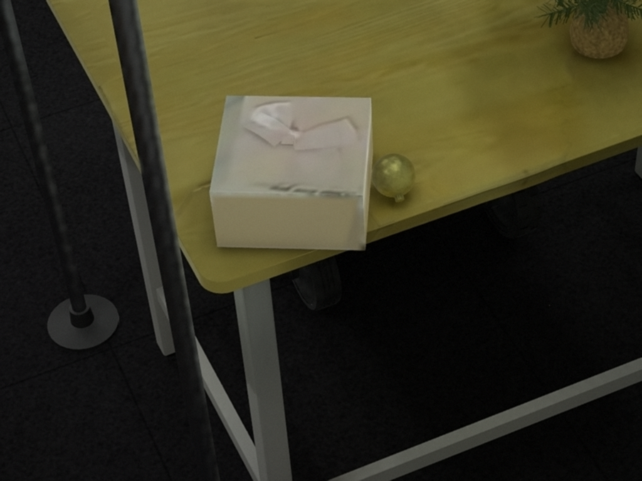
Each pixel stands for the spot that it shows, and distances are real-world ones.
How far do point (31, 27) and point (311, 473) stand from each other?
124.6 centimetres

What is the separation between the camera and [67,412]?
2490 millimetres

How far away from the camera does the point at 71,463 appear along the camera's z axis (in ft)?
7.945

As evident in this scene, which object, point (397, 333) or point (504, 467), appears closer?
point (504, 467)

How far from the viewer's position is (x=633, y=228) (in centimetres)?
269.9

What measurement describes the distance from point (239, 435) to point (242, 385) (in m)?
0.286

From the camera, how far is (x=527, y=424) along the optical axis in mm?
2247

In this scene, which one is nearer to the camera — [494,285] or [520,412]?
[520,412]

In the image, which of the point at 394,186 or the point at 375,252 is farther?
the point at 375,252

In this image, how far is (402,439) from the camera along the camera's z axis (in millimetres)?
2422

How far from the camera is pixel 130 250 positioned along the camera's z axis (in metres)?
2.724

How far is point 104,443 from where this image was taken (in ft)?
8.023

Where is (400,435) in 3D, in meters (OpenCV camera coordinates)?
(0.125, 0.305, 2.427)

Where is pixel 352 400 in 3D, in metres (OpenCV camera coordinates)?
(0.050, 0.255, 2.478)

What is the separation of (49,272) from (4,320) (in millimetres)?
123

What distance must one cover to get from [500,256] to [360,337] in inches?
11.70

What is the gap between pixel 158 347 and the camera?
2571mm

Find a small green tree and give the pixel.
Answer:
[602, 27]

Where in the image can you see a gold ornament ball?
[394,178]

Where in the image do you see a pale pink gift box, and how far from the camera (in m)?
(315,176), 1.653 m
